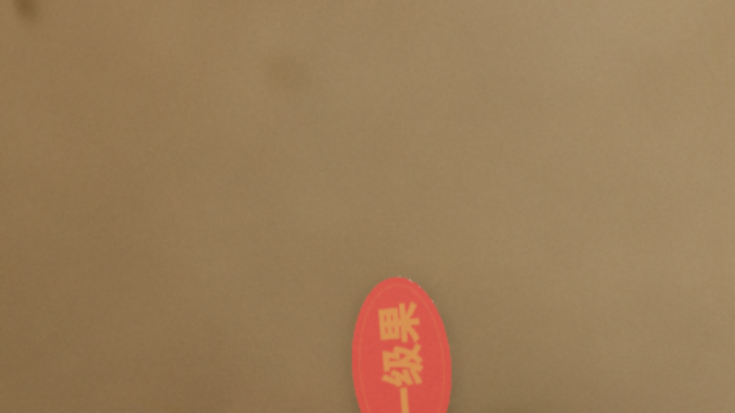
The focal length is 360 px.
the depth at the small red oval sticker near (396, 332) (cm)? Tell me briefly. Looking through the camera, the small red oval sticker near (396, 332) is about 12.0 centimetres away.
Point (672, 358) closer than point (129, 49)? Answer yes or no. yes
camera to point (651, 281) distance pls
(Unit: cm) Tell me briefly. The distance from the camera to point (651, 281) is 11.7 centimetres.
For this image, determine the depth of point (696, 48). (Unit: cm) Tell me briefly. Seen from the camera, point (696, 48) lies at a depth of 12.7 centimetres.
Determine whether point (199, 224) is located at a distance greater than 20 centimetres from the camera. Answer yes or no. no
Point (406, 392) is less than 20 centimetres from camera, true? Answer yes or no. yes
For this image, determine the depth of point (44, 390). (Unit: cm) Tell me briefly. Point (44, 390) lies at roughly 12.7 centimetres from the camera.
